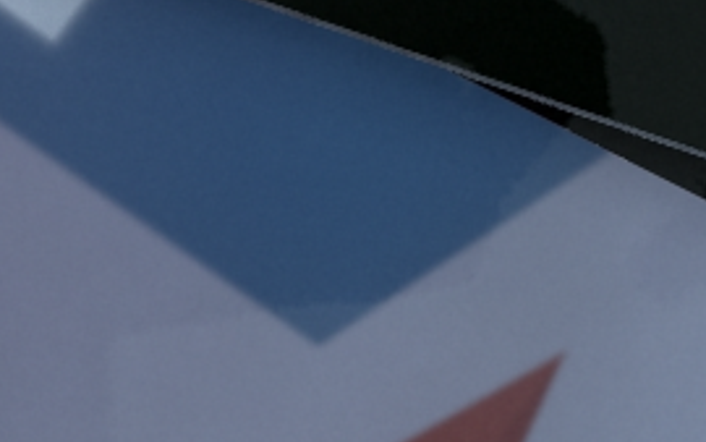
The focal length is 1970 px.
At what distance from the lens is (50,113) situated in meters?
0.146

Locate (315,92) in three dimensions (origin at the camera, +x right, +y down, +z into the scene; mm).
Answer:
(-3, -10, 149)

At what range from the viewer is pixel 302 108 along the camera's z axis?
150 millimetres

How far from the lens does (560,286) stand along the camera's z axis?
0.158 m

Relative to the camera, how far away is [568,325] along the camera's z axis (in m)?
0.159

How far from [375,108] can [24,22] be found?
2.7 centimetres

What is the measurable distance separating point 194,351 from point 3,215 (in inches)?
0.72

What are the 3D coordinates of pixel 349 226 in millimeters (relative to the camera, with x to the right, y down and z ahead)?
(0, 0, 153)

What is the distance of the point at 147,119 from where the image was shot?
14.7 centimetres

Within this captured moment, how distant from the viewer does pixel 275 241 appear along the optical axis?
0.152 m

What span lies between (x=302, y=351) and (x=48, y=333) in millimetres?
20

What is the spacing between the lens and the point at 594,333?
0.160 metres

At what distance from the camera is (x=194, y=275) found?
152mm

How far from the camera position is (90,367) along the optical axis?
0.152 m

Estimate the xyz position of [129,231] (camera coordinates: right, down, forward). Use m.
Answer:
(-0.017, 0.001, 0.150)
